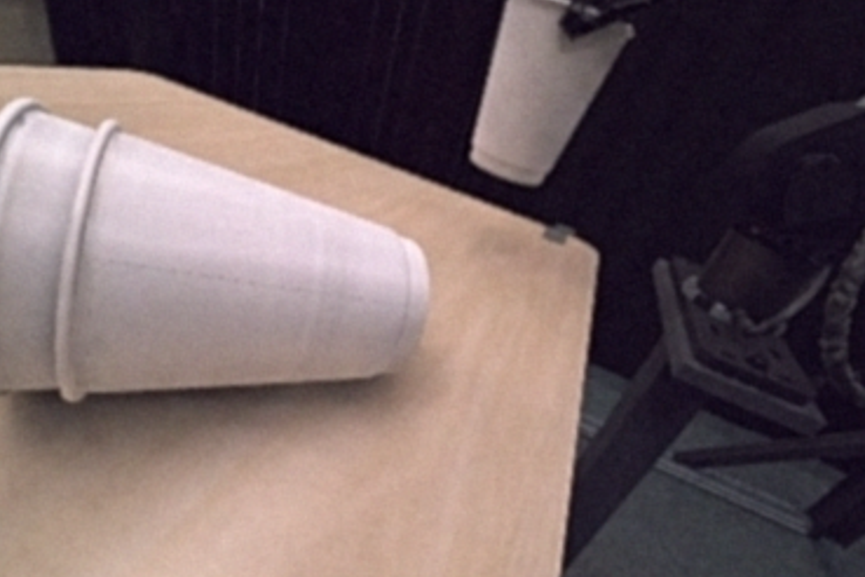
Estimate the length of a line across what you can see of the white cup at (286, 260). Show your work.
True size ~ 11.1 cm
Edge pixels: (63, 260), (423, 260)
Size in the image = 423 - 63 = 360 px
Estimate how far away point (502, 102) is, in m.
0.31
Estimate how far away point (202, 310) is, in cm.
12.6
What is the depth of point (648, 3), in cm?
25.1
